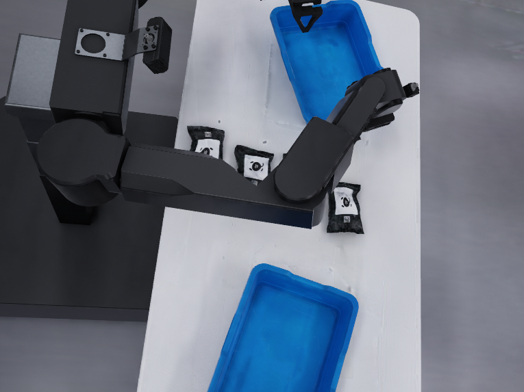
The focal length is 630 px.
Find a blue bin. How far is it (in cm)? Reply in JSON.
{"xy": [302, 338], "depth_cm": 132.1}
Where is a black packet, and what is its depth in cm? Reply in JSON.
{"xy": [346, 215], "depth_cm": 141.7}
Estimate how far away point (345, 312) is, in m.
1.326
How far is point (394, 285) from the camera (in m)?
1.423
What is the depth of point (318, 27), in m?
1.599
